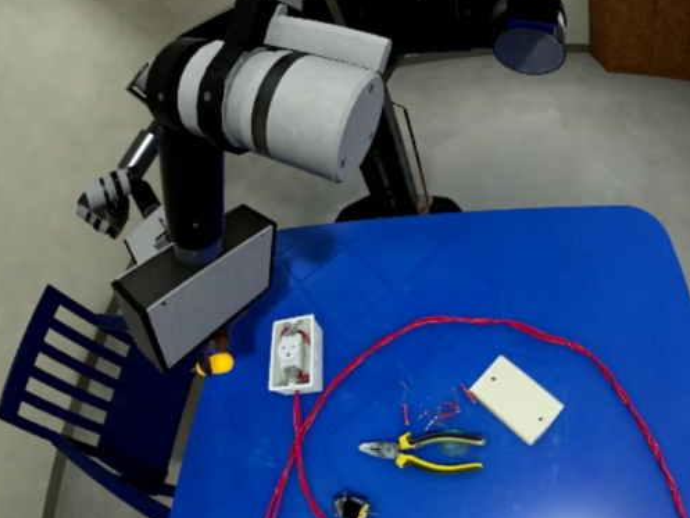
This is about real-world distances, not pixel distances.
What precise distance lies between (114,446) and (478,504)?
118.6 centimetres

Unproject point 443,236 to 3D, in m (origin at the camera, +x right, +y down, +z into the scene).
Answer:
(0.167, -0.039, 0.569)

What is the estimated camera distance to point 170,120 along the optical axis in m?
0.159

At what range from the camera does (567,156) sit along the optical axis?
154.3cm

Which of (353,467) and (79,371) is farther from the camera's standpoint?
(79,371)

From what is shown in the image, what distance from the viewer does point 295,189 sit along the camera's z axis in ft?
6.869

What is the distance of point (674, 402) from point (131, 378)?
1477 millimetres

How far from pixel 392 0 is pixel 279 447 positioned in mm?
658

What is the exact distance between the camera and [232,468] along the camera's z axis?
0.438 m

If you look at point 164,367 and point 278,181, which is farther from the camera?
point 278,181

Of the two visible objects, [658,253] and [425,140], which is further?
[425,140]

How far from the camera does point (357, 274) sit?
58.3cm

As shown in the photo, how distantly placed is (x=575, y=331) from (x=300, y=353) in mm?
394

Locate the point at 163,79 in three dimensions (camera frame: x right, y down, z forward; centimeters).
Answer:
(-9.1, -9.2, 14.2)

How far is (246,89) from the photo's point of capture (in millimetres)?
132

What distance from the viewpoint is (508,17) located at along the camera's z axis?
0.923 ft

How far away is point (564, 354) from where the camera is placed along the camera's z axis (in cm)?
38.6
